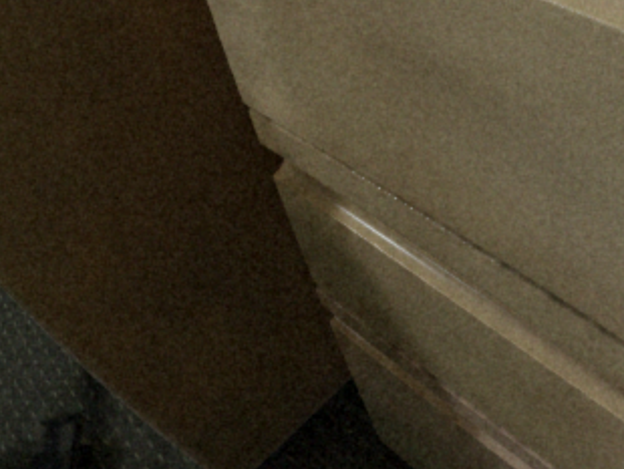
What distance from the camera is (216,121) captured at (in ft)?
1.174

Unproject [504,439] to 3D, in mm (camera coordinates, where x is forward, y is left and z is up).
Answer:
(286, -100, -109)

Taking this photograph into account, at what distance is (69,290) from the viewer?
1.121 feet

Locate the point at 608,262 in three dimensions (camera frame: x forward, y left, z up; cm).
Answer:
(13.4, -7.4, -0.6)

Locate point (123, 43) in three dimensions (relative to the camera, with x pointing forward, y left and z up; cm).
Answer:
(28.9, 10.1, 10.0)

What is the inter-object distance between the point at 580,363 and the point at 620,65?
13.1 centimetres

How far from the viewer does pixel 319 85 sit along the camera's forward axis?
0.194m

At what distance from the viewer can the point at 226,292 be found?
1.458ft

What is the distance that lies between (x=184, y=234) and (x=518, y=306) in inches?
10.00

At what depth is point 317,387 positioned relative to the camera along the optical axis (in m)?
0.618

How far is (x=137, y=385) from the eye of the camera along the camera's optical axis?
0.423m

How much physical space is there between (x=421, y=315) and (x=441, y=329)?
12mm

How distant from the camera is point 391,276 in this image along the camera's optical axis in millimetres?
258

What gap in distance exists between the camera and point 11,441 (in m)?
0.789

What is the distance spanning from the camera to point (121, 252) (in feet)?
1.174

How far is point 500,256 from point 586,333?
3.6cm

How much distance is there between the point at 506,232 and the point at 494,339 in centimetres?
6.9

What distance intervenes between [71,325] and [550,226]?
30.8 cm
